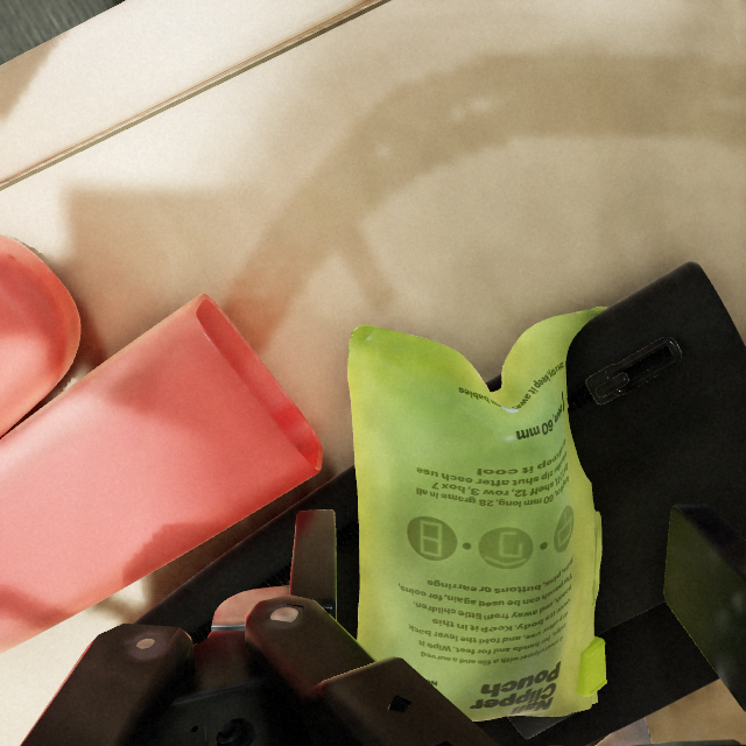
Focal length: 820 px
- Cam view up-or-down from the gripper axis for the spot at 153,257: up
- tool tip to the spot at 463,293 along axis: 2 cm
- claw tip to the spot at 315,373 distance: 5 cm
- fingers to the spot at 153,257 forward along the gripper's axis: 2 cm
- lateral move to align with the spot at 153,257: left: 7 cm
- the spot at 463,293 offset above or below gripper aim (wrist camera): up: 5 cm
